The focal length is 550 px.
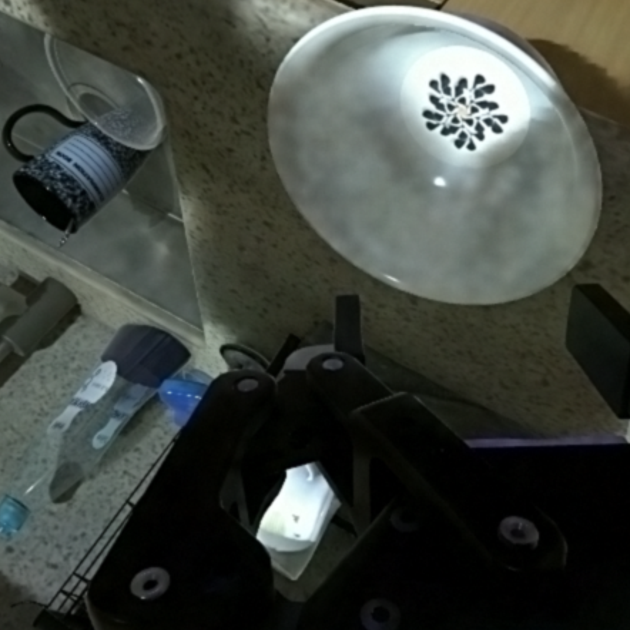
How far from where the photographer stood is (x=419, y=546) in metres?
0.080

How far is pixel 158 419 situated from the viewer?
782mm

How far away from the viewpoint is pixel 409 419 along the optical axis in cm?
9.6

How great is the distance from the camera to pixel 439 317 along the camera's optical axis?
1.337 ft

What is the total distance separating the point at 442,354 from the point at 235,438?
14.25 inches

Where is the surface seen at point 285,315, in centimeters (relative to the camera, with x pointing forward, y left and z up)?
(53.1, 2.8, 0.0)

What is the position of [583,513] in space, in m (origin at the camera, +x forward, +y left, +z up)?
(0.082, -0.041, -0.030)

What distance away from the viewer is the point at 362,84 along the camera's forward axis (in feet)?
0.867

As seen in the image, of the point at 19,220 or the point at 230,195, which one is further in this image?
the point at 19,220

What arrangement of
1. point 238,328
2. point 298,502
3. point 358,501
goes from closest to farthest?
point 358,501 → point 298,502 → point 238,328

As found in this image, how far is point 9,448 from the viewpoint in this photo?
2.450 feet

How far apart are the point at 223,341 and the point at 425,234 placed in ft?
1.352

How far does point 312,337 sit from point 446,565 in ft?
1.434

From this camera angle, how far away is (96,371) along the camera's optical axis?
0.726 meters

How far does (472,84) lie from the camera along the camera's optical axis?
9.79 inches

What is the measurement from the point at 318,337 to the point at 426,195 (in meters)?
0.236

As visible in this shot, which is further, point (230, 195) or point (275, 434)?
point (230, 195)
